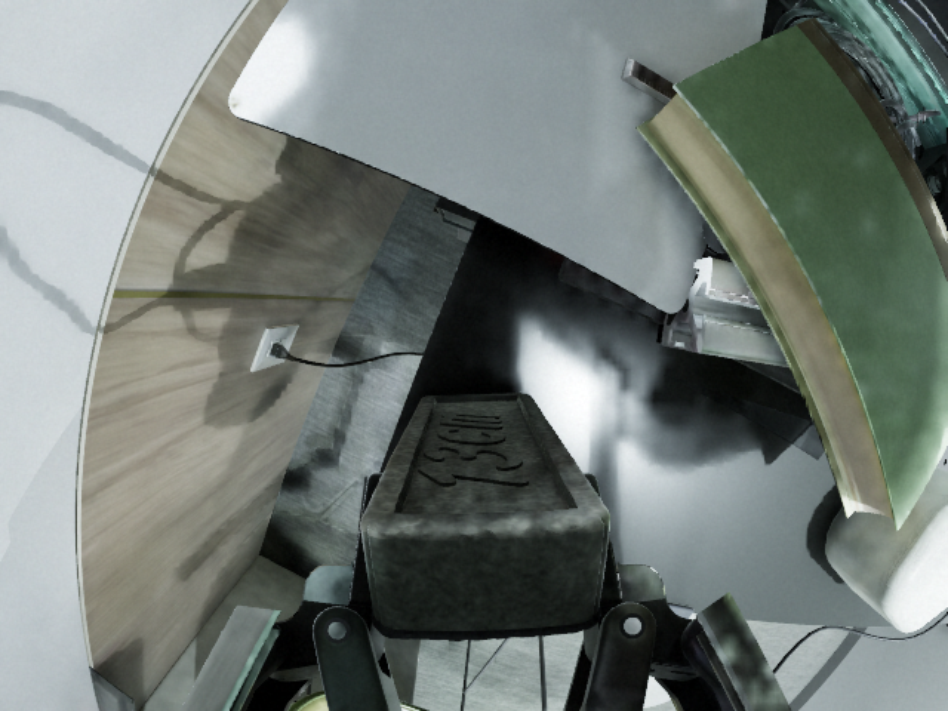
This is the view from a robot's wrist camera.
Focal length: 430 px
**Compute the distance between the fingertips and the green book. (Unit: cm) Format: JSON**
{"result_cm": 14.0}

